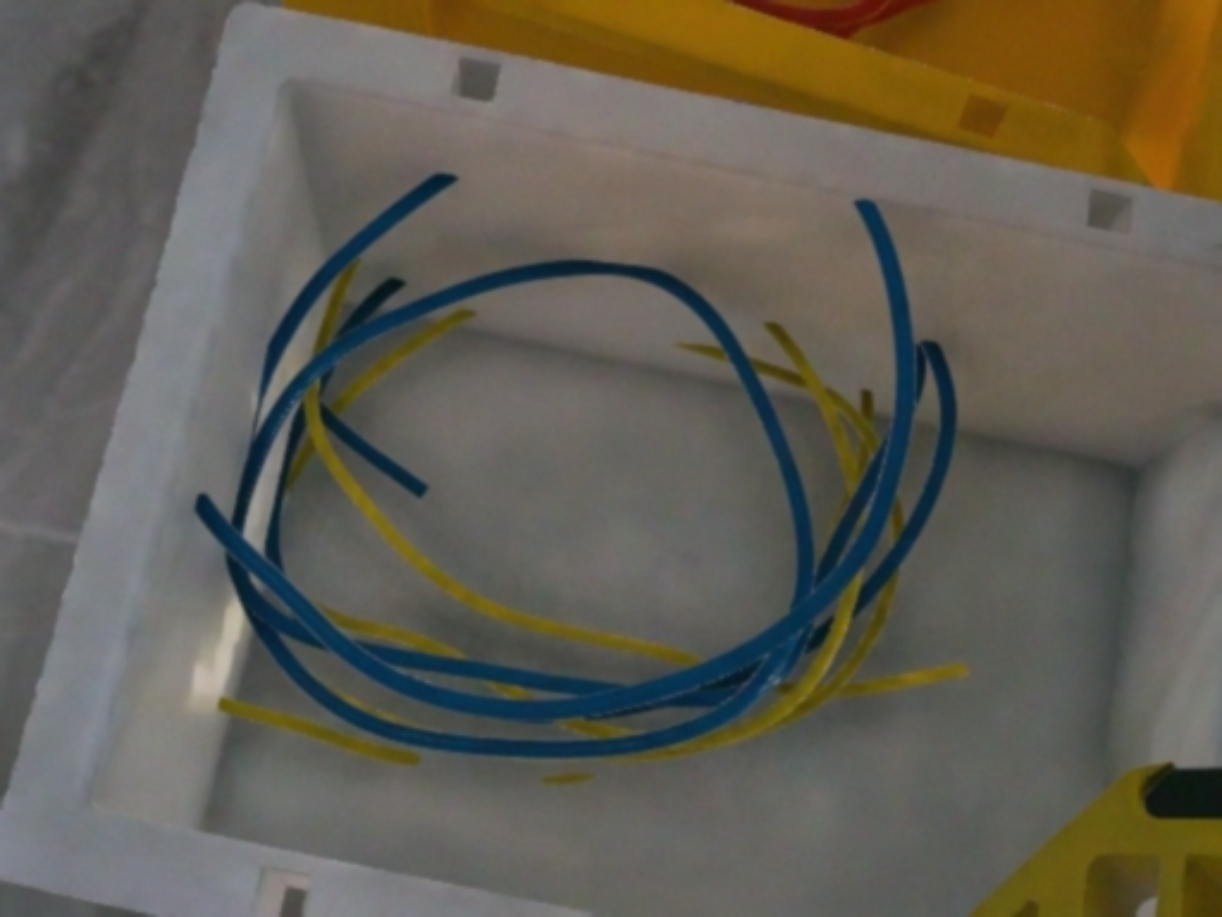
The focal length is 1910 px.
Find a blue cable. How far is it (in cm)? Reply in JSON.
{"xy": [729, 691], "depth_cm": 28.0}
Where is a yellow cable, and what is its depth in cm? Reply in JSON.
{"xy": [738, 734], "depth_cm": 28.6}
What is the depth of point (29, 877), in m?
0.225
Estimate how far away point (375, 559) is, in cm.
31.8
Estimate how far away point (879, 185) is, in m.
0.260
